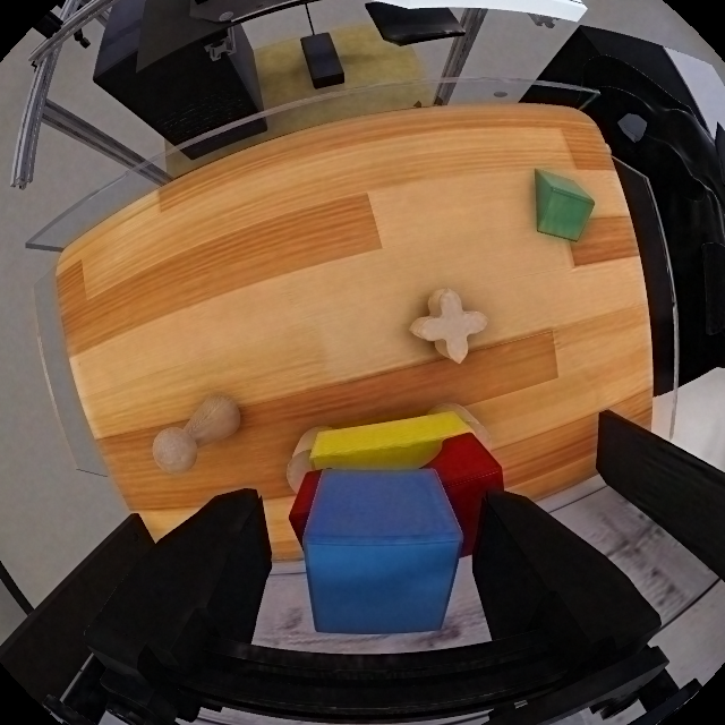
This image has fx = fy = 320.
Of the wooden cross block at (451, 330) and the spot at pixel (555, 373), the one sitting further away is the spot at pixel (555, 373).
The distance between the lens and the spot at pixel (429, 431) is 117 millimeters.
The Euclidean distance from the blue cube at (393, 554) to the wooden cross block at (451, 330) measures 103 millimeters.
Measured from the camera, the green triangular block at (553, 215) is 141 millimeters away.
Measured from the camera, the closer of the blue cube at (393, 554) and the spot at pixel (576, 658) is the spot at pixel (576, 658).
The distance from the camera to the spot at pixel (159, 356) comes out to 163 millimeters.
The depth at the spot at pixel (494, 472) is 78 millimeters.
